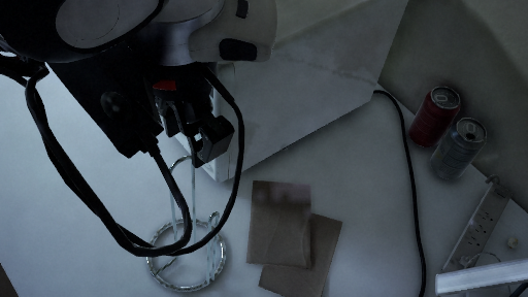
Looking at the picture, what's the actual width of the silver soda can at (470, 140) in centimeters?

I'd say 6.5 centimetres.

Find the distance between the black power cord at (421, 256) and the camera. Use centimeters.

It's about 87.9 centimetres away.

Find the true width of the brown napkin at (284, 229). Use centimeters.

roughly 10.9 centimetres

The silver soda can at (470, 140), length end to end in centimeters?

Roughly 12.8 centimetres at its longest.

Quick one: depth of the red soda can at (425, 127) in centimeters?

Roughly 97.9 centimetres from the viewpoint.

